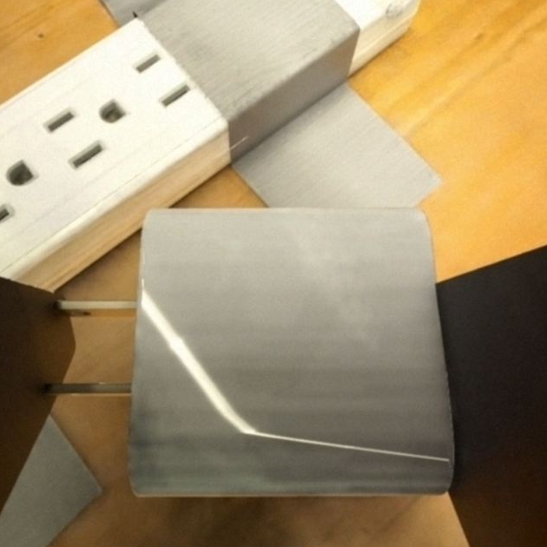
Project the fingertip-to-duct tape located at (213, 15) vector onto the approach axis: how long is it? Give it in mm. Digits only. -> 90
How much do the fingers need to go left or right to get in line with the duct tape located at (213, 15)? Give it in mm. -> left: 7
